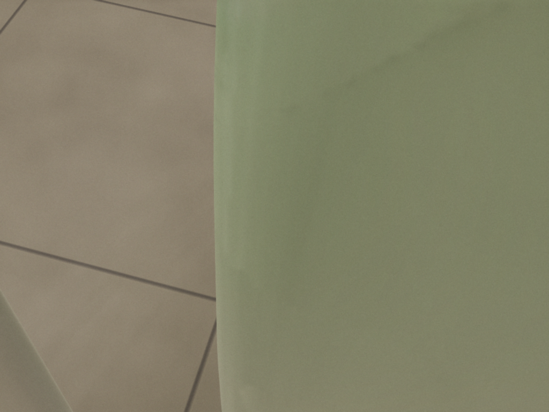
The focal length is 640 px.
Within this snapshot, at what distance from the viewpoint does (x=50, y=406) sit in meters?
0.241

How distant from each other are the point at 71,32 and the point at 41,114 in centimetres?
22.5

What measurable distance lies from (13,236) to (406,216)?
0.946 m

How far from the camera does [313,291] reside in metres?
0.228

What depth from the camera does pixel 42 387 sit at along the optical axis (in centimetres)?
22.9

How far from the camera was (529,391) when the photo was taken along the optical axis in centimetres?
24.4

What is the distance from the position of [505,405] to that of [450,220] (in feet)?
0.394

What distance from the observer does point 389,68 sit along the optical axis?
0.144 metres

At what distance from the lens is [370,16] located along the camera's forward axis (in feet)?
0.447

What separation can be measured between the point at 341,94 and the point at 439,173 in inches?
1.31

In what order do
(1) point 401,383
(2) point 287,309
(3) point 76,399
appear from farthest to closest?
(3) point 76,399 → (1) point 401,383 → (2) point 287,309

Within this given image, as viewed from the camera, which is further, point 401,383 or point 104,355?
point 104,355

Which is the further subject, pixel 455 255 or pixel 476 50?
pixel 455 255

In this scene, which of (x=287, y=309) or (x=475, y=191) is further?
(x=287, y=309)

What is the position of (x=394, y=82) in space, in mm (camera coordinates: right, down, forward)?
(27, -28, 147)

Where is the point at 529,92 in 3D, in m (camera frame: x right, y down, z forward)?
(0.055, -0.025, 0.139)

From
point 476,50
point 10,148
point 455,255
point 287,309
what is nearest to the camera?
point 476,50

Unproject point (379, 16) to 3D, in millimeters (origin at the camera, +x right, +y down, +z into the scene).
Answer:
(22, -40, 135)

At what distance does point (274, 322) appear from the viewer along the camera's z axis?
26.0 centimetres

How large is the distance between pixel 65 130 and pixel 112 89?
0.414 feet

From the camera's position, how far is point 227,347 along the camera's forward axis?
12.51 inches

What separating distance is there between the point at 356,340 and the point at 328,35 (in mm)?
139

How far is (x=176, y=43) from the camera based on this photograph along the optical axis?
1.299m
